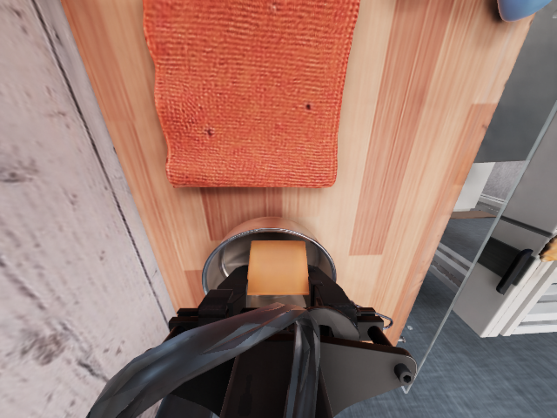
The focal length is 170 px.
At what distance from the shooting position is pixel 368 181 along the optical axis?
12.9cm

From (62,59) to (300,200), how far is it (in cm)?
15.0

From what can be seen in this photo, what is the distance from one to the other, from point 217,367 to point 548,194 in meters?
0.300

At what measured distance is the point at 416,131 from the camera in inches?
4.57

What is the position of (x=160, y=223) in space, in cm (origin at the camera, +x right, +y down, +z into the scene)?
(-9.4, 1.1, 13.7)

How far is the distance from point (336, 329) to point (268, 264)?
5.1 cm

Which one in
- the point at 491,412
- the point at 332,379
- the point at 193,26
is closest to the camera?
the point at 332,379

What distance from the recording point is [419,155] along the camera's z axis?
0.401 feet

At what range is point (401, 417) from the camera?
22.6 cm

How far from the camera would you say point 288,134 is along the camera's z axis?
0.108m

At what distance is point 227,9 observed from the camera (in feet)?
0.272

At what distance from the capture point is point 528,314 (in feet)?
0.680

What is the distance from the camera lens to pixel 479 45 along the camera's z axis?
0.324 feet

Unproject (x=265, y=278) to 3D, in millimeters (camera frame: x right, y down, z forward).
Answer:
(-8, 42, 105)

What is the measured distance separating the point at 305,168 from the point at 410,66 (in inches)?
3.29

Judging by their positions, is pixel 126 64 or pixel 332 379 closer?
pixel 332 379

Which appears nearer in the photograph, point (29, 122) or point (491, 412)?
point (29, 122)

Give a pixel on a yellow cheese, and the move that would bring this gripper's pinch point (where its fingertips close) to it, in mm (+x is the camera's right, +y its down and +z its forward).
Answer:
[272, 270], offset (-3, -14, -19)
